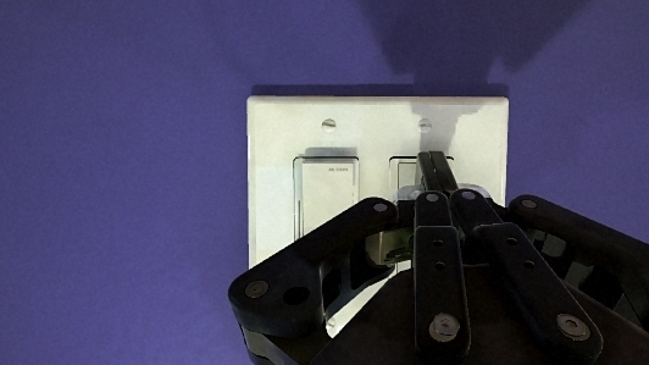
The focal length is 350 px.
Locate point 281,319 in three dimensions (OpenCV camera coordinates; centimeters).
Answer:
(-0.9, 3.1, 8.0)

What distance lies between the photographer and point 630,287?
0.082 metres

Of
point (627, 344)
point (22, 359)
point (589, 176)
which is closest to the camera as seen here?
point (627, 344)

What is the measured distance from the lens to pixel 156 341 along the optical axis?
18.7 centimetres

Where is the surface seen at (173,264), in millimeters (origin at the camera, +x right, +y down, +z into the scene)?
(-74, 42, 187)

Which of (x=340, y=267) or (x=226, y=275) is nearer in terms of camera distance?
(x=340, y=267)

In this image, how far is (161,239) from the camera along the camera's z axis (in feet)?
0.616

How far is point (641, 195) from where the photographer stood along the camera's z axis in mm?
162

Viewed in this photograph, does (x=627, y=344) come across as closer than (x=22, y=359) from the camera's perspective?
Yes

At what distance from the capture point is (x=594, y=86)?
16.6cm

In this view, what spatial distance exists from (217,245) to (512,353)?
0.149m

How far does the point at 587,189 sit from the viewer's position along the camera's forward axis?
165 millimetres

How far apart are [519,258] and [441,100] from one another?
0.341 ft

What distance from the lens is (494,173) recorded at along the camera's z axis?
0.539 feet

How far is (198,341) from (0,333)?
9.9cm

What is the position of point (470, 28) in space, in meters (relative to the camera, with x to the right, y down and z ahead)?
(0.073, -0.075, 0.173)

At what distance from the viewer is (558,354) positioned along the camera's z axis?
6.2 centimetres

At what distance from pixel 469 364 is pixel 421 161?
0.310 feet

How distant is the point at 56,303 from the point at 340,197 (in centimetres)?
15.4

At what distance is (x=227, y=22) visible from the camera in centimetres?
18.6

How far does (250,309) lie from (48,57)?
0.183 m

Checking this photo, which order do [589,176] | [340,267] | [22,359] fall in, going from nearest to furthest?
1. [340,267]
2. [589,176]
3. [22,359]

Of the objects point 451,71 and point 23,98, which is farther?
point 23,98
